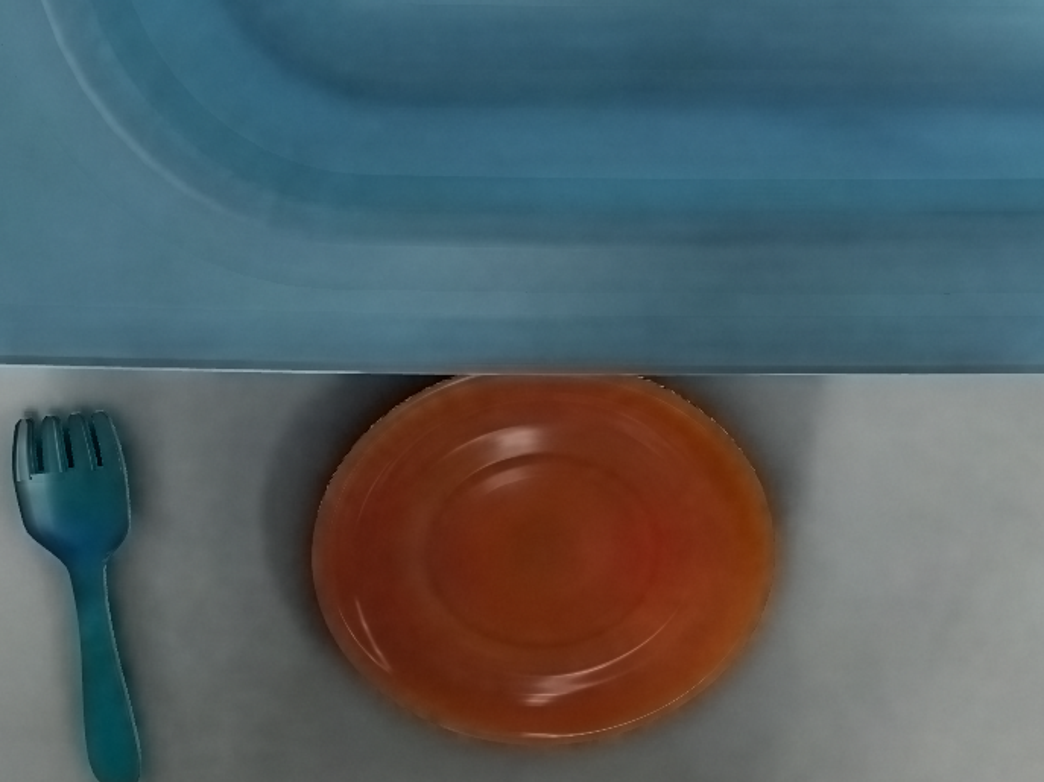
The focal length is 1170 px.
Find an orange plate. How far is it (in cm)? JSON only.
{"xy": [561, 583], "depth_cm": 26.3}
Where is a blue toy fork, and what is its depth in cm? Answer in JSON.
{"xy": [88, 510], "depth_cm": 25.0}
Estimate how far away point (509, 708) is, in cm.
27.7
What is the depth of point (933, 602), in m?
0.272
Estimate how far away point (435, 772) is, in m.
0.295
